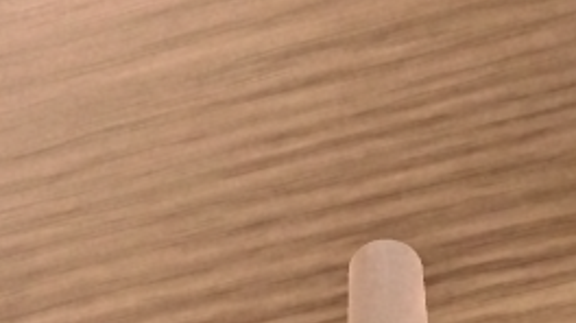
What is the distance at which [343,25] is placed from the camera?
0.144 meters

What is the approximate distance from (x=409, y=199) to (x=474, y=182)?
0.40 inches

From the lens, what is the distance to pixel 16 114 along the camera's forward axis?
0.151 metres

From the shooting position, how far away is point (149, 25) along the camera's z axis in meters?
0.145

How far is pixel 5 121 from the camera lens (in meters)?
0.152

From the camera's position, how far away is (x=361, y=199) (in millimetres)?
154

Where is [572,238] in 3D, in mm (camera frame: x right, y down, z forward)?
(44, 12, 154)

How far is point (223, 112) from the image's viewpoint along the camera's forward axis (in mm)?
150

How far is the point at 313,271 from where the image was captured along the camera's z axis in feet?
0.520

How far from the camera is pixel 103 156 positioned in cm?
15.3

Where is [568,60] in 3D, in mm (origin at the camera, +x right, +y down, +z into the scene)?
(40, -14, 144)

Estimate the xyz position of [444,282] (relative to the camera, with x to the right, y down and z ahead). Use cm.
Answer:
(2.4, 1.9, 15.8)

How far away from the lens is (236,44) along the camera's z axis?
14.6 centimetres
